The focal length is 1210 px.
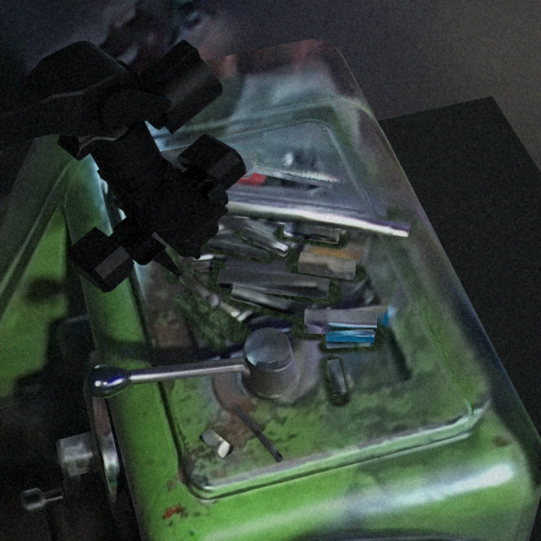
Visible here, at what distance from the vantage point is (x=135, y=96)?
1.02 metres

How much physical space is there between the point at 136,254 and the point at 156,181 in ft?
0.26

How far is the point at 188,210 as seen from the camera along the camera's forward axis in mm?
1101

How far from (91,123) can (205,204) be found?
14.0 cm

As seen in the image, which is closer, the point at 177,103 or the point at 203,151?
the point at 177,103

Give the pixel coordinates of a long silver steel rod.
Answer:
(275,212)

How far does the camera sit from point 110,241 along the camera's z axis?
3.719 ft

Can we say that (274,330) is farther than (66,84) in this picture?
Yes

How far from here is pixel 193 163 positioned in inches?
46.02

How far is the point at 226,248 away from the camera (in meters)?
1.29

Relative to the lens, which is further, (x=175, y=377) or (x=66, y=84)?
(x=175, y=377)

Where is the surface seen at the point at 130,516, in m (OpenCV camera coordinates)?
(-0.150, 0.264, 1.304)

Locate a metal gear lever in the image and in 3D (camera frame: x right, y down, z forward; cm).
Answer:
[279, 378], at (0.8, 10.2, 115.1)

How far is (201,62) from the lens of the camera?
1089 mm

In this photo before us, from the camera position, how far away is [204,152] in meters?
1.18

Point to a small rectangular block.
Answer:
(352, 337)

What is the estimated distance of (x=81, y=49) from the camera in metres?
1.03

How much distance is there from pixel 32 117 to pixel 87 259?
0.18m

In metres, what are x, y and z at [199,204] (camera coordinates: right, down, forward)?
(-0.064, -0.060, 1.104)

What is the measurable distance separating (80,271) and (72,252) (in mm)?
20
